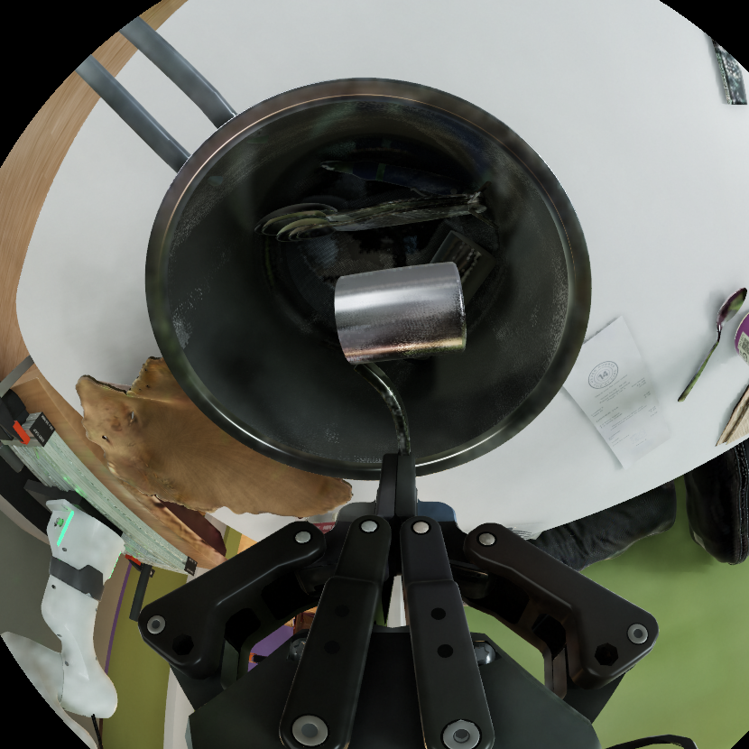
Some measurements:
**How far left/right must the TCP travel to sit in line with the white paper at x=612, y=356? Use inches.**
7.2 in to the right.

**To line the hand up with the silver spoon at x=731, y=303, how far left or right, and how far up or down? Use inches.**
12.7 in to the right and 3.4 in up.

**In image space from the wrist cam, does the gripper go up or down toward the white paper?**
Up.

**Is the silver spoon at x=731, y=303 still farther away than 9.2 in along the line the tool tip is pointing? (Y/N)**
N.

